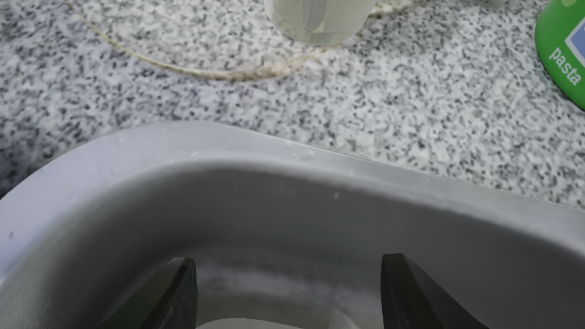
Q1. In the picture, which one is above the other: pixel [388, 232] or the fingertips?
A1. Pixel [388, 232]

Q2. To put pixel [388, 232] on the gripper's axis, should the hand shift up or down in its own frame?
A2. down

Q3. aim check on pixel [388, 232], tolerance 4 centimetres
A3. No

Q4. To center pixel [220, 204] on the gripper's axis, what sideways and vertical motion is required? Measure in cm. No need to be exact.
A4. 4 left, 3 down

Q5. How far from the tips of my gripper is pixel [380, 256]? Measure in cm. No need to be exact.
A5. 23

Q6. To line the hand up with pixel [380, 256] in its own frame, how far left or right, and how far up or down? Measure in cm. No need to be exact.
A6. 6 right, 8 down

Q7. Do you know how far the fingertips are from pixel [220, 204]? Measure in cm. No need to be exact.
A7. 17

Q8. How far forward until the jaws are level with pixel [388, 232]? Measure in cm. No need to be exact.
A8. 17

